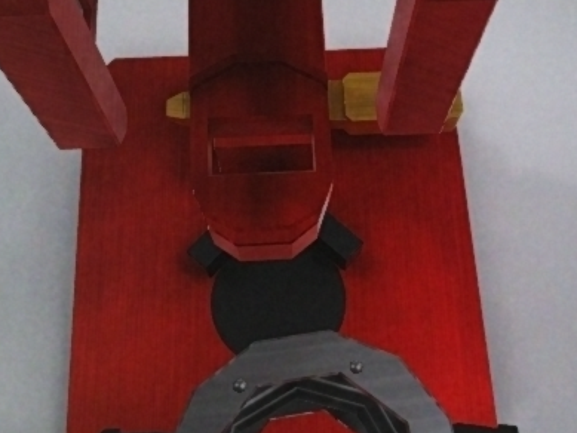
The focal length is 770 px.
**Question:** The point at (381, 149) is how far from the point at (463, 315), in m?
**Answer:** about 0.058 meters

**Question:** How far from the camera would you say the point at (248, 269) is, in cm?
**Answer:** about 23.3 centimeters

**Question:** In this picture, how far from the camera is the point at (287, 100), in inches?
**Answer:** about 4.8 inches

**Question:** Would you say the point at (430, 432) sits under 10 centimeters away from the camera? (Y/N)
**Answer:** Y

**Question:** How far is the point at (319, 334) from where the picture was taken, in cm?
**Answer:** about 7.3 centimeters

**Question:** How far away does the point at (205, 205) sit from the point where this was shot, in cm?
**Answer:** about 11.7 centimeters

